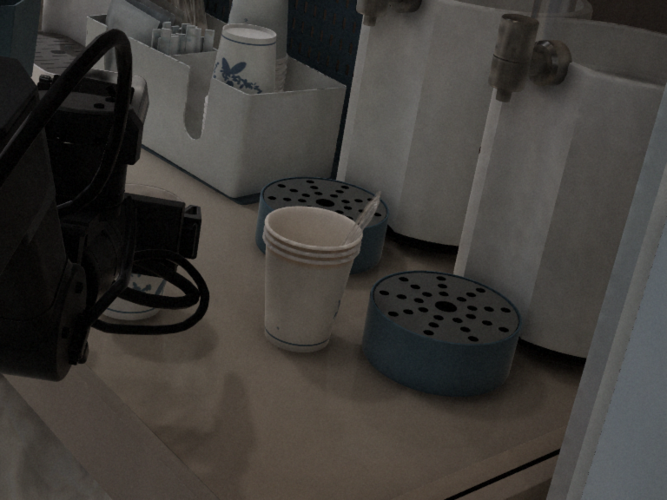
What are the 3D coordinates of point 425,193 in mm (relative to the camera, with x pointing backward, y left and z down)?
(-989, -82, -51)

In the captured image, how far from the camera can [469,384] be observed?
2.620 ft

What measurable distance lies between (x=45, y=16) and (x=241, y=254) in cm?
58.9

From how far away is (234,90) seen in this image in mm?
1035

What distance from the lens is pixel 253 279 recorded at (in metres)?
0.925

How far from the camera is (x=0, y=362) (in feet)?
1.697

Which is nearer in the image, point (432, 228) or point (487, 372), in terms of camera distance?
point (487, 372)

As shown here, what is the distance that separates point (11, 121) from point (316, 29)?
2.738 ft

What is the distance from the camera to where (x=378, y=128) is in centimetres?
101.7

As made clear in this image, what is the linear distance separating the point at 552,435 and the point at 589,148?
20.8 cm

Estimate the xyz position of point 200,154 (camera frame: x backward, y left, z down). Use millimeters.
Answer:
(-1090, 132, -94)

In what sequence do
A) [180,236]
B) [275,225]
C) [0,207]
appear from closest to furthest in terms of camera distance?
[0,207]
[180,236]
[275,225]

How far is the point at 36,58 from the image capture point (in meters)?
1.284

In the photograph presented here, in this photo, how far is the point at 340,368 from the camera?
816 millimetres

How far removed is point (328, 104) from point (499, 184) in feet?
0.956

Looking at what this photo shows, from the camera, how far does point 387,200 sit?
1.024 metres

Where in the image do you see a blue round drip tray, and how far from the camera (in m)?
(454, 322), 0.813 m

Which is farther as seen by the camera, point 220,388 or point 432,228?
point 432,228
